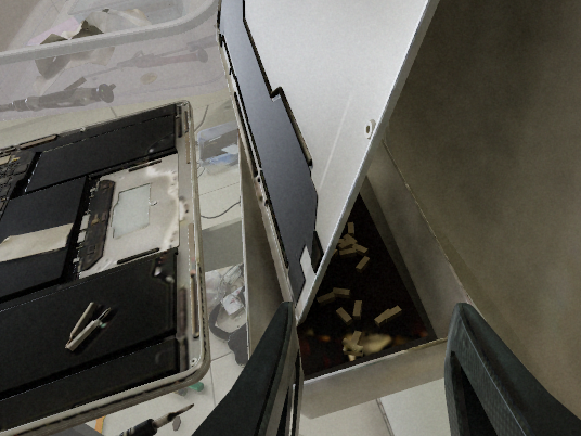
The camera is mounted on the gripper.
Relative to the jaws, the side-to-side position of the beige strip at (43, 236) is 21.2 centimetres to the left.
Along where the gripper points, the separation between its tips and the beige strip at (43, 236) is 14.8 centimetres.
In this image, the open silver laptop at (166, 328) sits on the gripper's left.
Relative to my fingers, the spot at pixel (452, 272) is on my right.
